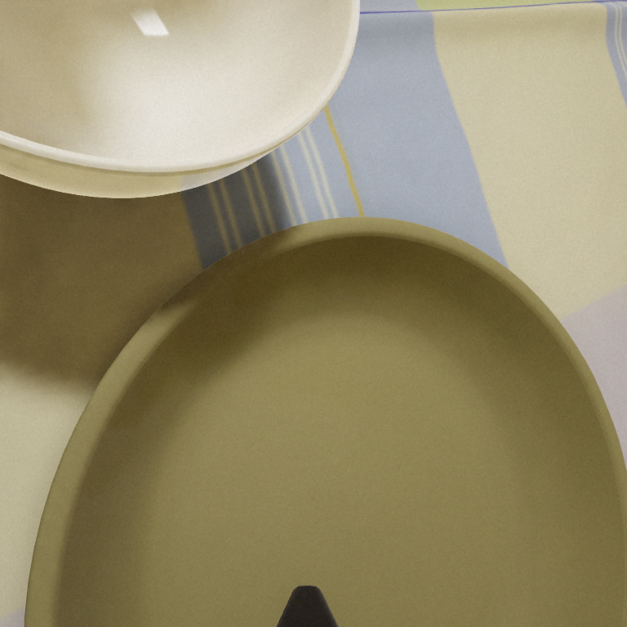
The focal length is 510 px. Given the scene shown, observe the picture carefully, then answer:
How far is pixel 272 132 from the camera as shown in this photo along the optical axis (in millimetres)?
127

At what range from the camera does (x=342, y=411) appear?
190 mm

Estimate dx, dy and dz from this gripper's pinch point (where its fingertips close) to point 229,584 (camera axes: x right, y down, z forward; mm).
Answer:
(-25, 29, 65)

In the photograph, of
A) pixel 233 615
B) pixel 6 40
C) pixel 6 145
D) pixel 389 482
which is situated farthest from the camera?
pixel 389 482

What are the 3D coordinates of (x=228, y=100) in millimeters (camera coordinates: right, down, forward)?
(-26, -65, 155)

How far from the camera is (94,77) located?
0.484 ft

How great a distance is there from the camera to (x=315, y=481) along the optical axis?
0.590ft

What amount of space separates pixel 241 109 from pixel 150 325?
0.07 metres

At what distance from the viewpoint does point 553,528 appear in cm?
21.2

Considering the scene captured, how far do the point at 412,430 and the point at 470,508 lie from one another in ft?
0.14

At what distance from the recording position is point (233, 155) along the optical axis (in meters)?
0.10

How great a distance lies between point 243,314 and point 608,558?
0.562ft

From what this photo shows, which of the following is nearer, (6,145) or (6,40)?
(6,145)

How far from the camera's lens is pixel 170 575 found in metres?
0.15

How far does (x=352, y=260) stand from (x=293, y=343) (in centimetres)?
3.7

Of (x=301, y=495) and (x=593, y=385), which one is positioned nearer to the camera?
(x=301, y=495)

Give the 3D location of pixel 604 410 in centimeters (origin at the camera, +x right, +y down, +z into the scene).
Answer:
(11.6, 3.9, 20.4)

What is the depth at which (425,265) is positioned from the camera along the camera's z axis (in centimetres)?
18.8

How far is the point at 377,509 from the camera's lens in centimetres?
18.8

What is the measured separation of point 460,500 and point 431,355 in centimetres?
5.9

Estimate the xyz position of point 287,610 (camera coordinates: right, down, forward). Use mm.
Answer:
(-4, 49, 84)

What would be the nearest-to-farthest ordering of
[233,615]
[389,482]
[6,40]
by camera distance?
[6,40], [233,615], [389,482]

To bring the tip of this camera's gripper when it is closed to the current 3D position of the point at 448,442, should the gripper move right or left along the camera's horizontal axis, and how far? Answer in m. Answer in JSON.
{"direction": "right", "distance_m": 0.056}

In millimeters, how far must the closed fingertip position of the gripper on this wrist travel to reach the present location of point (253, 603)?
78

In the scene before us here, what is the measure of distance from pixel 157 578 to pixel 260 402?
61 millimetres

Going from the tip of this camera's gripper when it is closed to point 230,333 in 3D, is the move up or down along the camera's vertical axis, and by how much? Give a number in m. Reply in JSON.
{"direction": "up", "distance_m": 0.050}
